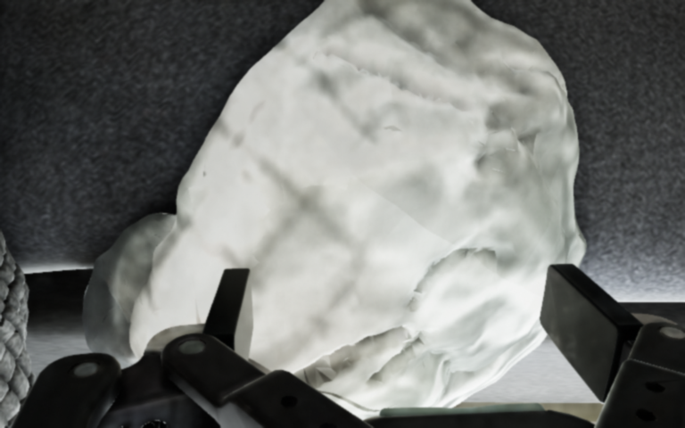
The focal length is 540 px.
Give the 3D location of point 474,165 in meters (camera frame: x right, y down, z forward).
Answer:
(0.047, -0.017, 0.193)

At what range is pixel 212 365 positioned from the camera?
3.96 inches

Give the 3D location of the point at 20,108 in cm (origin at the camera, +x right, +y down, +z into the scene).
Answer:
(-13.4, -4.4, 22.5)

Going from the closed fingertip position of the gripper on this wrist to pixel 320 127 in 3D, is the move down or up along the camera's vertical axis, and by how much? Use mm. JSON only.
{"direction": "up", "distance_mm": 48}

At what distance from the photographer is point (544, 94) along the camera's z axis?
20.1 cm

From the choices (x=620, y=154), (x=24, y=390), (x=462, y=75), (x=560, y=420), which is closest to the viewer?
(x=560, y=420)

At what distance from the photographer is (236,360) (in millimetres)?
102

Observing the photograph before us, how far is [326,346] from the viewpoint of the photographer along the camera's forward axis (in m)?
0.206

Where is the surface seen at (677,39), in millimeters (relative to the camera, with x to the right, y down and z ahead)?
(162, -84, 261)

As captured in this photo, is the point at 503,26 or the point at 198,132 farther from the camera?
the point at 198,132

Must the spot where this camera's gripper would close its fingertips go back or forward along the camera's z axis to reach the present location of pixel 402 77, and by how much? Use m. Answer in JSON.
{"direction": "forward", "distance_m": 0.025}

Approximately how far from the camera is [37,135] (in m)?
0.227

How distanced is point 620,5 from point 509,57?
3.70 inches

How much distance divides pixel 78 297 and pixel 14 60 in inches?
6.56

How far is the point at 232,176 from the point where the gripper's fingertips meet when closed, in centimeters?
6.6

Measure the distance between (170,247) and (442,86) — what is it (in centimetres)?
12.3

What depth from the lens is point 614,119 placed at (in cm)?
25.0

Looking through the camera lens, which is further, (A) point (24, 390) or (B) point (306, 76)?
(A) point (24, 390)

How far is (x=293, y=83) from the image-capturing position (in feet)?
0.607

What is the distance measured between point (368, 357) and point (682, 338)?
12.2 centimetres

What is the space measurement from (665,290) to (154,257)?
0.247 metres

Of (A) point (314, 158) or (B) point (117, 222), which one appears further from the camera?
(B) point (117, 222)

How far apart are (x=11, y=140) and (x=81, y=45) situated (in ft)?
0.165

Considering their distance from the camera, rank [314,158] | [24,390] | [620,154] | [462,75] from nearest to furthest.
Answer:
[314,158] → [462,75] → [24,390] → [620,154]

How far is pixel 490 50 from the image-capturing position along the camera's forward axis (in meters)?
0.203

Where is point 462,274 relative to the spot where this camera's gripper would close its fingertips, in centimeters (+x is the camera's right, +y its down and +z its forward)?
(3.1, 0.4, 3.9)
